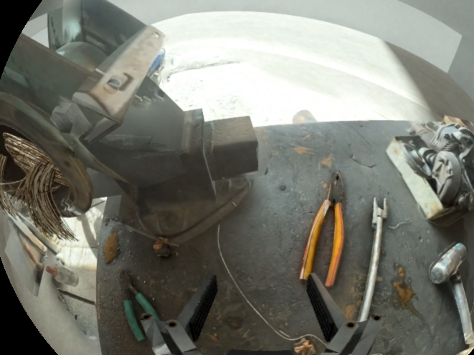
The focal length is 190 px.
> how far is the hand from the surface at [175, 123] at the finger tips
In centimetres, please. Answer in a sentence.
Measured at the fingertips, my distance to the surface at [175, 123] is 21.0 centimeters.
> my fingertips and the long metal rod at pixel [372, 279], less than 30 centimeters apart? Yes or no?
Yes.
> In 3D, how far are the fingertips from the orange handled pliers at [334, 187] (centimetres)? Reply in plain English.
Straight-line range from the fingertips to the orange handled pliers: 22.8 centimeters.
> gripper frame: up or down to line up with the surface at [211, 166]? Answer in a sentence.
In gripper coordinates, pointing straight at the surface at [211, 166] requires the gripper to move up.
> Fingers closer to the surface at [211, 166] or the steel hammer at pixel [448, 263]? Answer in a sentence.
Between the steel hammer at pixel [448, 263] and the surface at [211, 166], my fingertips are closest to the surface at [211, 166].
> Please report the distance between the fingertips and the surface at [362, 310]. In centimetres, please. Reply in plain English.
Straight-line range from the fingertips to the surface at [362, 310]: 17.7 centimeters.
